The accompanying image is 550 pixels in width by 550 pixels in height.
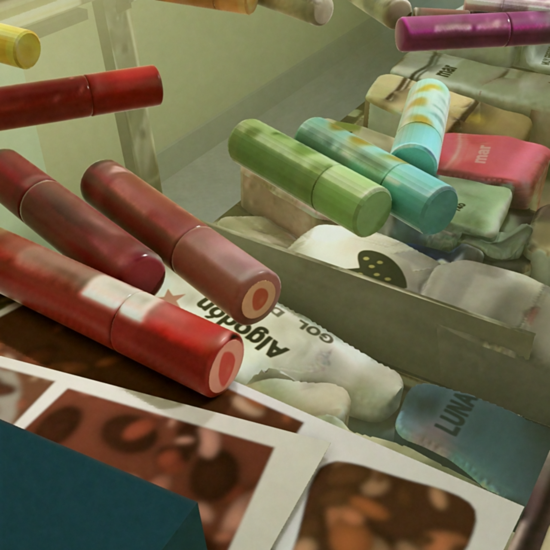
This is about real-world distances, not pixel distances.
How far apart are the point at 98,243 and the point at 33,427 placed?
62 millimetres

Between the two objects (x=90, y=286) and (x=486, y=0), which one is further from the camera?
(x=486, y=0)

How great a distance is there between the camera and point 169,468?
7.26 inches

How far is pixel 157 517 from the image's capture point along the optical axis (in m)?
0.091

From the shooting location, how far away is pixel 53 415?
197 millimetres

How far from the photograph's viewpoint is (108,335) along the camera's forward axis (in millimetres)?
212

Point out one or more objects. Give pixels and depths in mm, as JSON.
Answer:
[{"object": "purple gloss tube", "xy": [470, 29], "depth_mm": 417}, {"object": "red gloss tube", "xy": [186, 346], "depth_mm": 200}, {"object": "mint lip balm", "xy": [435, 96], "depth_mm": 330}, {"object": "green lip balm", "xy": [285, 159], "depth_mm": 285}]

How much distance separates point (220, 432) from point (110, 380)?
0.035 metres

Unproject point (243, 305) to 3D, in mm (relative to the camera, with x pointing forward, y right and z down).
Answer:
(225, -8, 8)

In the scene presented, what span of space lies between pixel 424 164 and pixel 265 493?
0.501ft

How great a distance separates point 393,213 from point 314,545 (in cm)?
13.4

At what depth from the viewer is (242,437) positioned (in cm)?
19.2

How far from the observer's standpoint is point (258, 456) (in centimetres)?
18.8

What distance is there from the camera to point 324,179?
0.895ft

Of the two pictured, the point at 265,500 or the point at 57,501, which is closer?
the point at 57,501

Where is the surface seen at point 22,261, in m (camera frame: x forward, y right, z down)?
(0.226, -0.068, -0.004)

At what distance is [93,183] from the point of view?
10.67 inches

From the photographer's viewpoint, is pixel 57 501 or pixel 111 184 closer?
pixel 57 501
